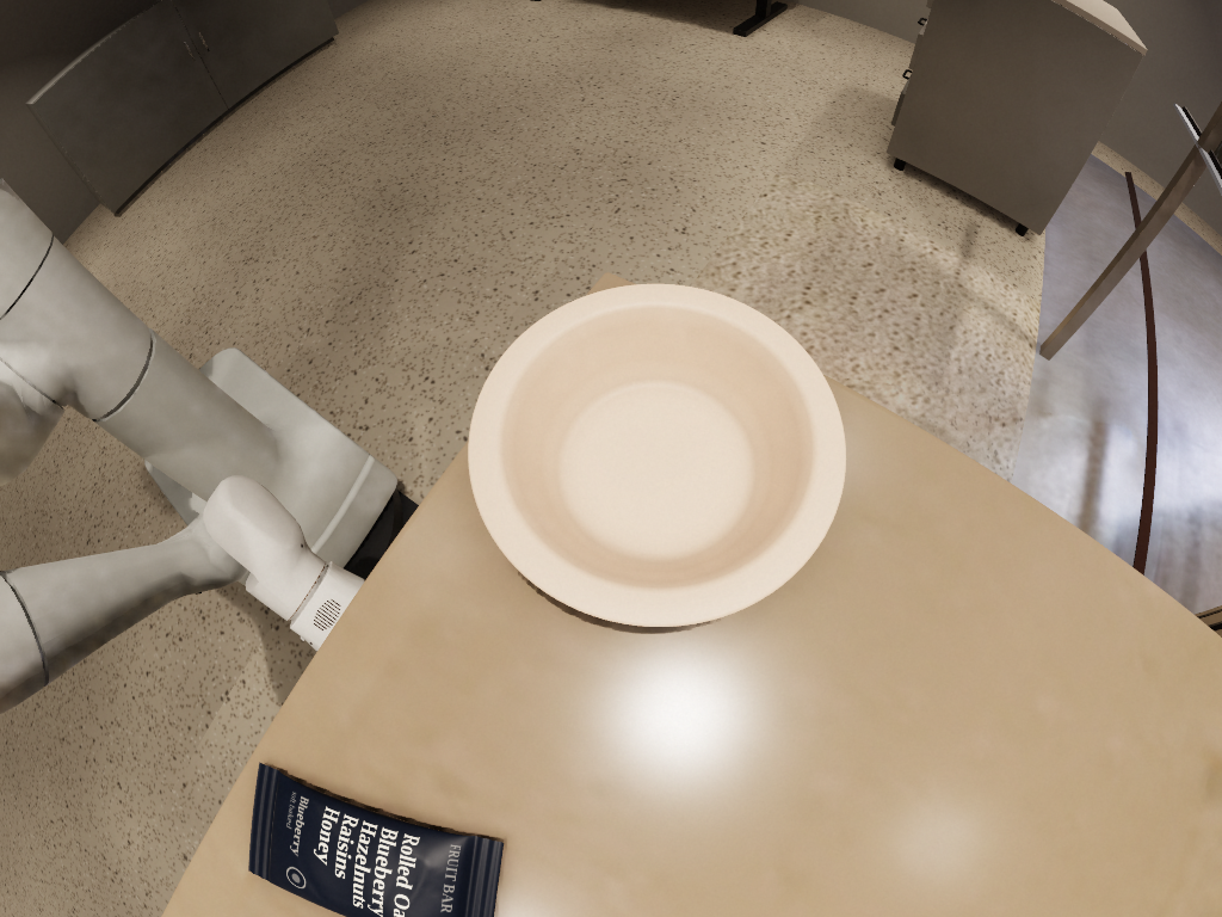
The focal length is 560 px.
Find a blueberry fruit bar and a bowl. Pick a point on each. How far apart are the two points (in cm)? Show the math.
Blueberry fruit bar: pixel (355, 866), depth ≈ 17.5 cm
Bowl: pixel (599, 477), depth ≈ 25.8 cm
Offset in the image plane ≈ 19.6 cm
Depth offset = 25.8 − 17.5 = 8.3 cm
Straight-line distance = √(offset in the image plane² + depth offset²) = √(19.6² + 8.3²) = 21.3 cm
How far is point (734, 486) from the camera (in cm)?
25.2
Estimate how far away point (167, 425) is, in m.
0.598
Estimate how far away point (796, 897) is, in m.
0.176
